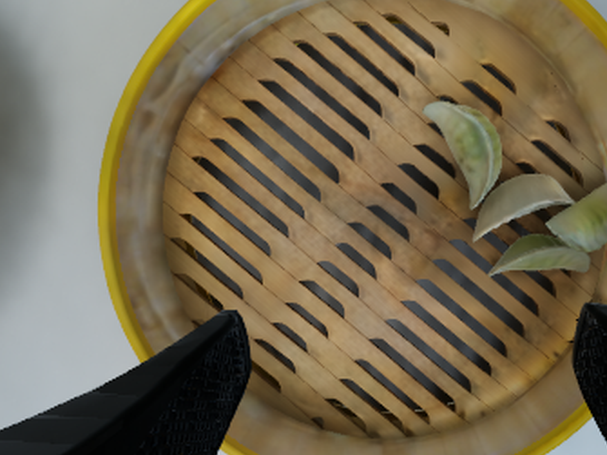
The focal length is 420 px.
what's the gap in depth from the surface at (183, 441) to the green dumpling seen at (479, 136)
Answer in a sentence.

The green dumpling seen at (479, 136) is 9.5 cm farther back.

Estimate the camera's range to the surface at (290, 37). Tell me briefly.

Somewhere near 23.3 cm.

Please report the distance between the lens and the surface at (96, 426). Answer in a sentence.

I'd estimate 7.3 cm.

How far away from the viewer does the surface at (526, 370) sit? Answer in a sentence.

The camera is 21.0 cm from the surface at (526, 370).

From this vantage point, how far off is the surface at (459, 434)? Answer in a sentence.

I'd estimate 21.2 cm.

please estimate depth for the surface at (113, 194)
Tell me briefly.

About 20.7 cm.

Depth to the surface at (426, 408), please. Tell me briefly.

Somewhere near 22.2 cm.

